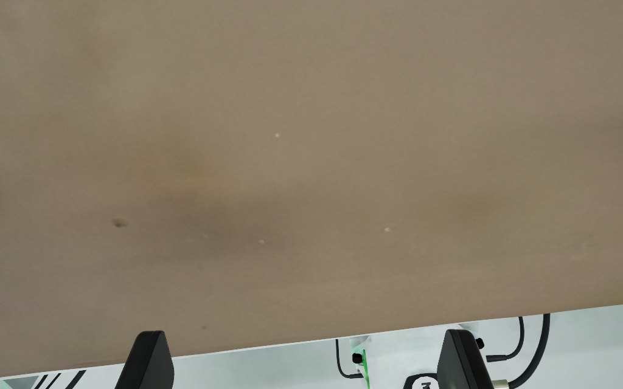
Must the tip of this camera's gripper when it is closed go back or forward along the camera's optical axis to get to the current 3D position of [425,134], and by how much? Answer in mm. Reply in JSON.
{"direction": "forward", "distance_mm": 210}

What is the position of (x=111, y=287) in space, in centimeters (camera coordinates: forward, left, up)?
(44.2, 20.6, -9.6)

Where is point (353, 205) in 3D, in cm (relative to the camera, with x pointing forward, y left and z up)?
(37.9, -3.7, -0.9)

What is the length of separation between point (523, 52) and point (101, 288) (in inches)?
17.26

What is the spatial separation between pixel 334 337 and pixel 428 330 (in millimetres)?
163

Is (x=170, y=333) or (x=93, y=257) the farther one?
(x=170, y=333)

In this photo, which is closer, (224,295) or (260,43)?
(260,43)

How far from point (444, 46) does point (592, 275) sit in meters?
0.281

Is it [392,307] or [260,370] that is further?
[260,370]

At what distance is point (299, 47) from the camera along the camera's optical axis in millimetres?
305

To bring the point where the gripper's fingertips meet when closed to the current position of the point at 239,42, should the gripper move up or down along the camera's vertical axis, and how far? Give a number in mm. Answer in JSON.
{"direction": "up", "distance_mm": 147}

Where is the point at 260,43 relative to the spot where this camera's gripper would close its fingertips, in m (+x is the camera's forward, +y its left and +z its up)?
(0.175, 0.034, 0.147)

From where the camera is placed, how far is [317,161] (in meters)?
0.356

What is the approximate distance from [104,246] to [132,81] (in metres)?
0.174

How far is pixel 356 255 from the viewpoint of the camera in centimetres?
41.1

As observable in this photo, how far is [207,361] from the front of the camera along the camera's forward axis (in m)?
1.279

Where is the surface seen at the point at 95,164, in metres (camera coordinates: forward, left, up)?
(0.362, 0.182, 0.025)

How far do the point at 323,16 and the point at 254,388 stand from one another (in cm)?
110.6

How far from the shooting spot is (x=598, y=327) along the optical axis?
43.85 inches

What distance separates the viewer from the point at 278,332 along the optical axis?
1.558 feet

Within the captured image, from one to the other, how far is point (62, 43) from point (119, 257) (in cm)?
20.3

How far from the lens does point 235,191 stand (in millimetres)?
374

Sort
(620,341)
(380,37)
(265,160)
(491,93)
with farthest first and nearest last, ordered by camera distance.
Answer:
1. (620,341)
2. (265,160)
3. (491,93)
4. (380,37)

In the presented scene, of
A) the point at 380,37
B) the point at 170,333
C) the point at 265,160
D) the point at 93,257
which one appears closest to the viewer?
the point at 380,37

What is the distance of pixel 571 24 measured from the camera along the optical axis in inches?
11.53

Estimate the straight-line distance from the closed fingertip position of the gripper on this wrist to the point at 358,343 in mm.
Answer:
571

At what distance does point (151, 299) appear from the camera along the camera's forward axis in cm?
45.0
